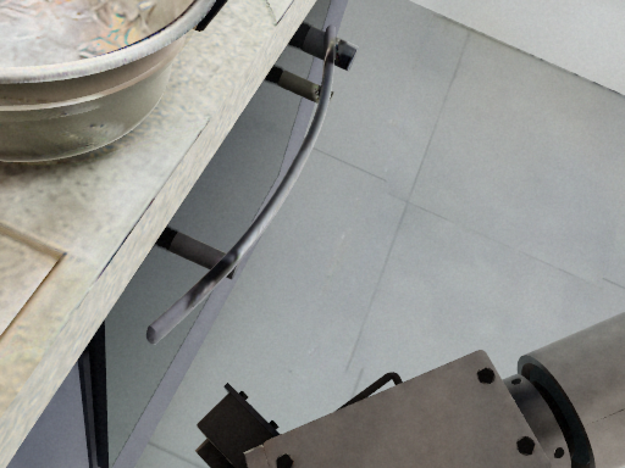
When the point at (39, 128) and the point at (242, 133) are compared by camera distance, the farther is the point at (242, 133).
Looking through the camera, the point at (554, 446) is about 8.6 inches away.
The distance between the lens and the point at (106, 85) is 12.2 inches.
